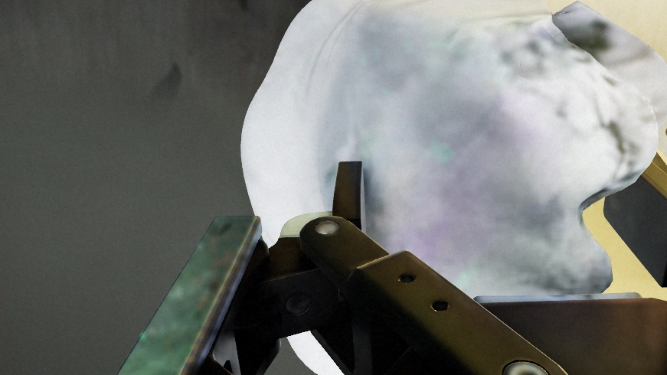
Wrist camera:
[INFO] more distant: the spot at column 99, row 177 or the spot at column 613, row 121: spot at column 99, row 177
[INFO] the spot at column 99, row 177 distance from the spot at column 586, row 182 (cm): 141.3
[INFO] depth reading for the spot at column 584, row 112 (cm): 10.5
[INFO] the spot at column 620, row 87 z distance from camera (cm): 10.9
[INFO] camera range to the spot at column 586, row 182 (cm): 11.0
